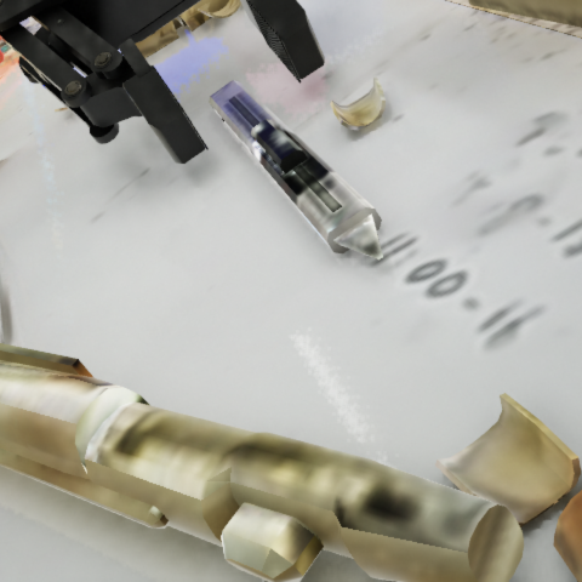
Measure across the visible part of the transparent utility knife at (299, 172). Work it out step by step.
True size ≈ 1.1 cm
Endpoints: (282, 190), (318, 155)
Size in the image = sqrt((318 - 282)^2 + (190 - 155)^2) = 50 px
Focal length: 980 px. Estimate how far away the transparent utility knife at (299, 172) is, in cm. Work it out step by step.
Depth = focal length * true size / size in the image = 980 * 1.1 / 50 = 21.6 cm
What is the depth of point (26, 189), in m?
0.329
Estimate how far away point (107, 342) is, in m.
0.200
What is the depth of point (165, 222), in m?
0.233
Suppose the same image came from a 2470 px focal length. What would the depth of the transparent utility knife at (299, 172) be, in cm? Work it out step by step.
Depth = focal length * true size / size in the image = 2470 * 1.1 / 50 = 54.3 cm
